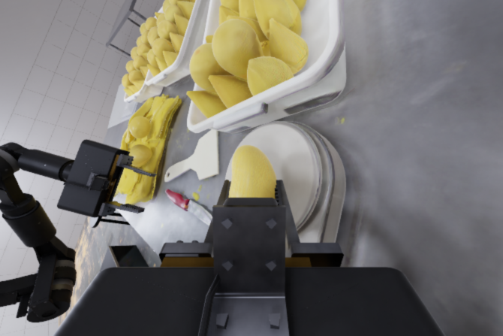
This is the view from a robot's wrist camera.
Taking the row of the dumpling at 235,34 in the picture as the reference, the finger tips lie below it.
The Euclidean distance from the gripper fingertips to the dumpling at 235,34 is 18.0 centimeters.
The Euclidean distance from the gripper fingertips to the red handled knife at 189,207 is 28.0 centimeters.
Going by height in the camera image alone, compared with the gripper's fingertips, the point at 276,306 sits lower.
